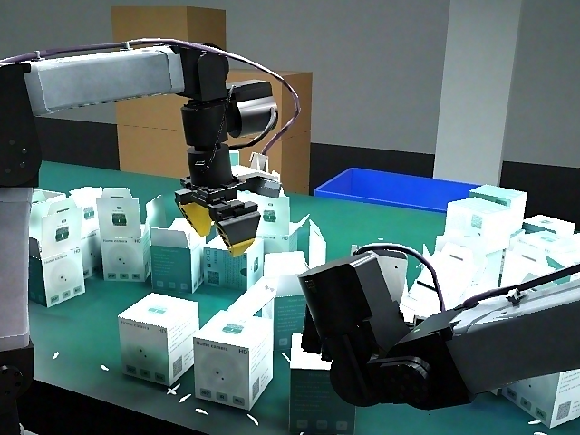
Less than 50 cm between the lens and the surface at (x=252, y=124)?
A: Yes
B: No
B: No
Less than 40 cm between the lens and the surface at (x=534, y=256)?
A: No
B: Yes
A: No
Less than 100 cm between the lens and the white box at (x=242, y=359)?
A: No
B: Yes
B: Yes
